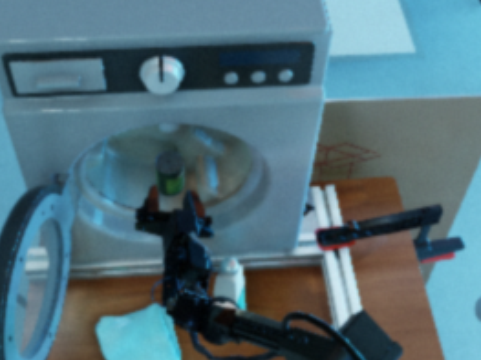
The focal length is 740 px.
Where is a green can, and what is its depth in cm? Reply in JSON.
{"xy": [171, 187], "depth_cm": 111.2}
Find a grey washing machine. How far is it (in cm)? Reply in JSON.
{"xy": [225, 13], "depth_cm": 84.2}
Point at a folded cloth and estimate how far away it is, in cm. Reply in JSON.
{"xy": [150, 355], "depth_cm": 105.9}
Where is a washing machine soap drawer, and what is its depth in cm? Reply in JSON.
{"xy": [70, 79], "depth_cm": 83.9}
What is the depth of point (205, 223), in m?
0.945
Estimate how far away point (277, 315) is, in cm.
111.5
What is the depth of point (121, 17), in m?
0.835
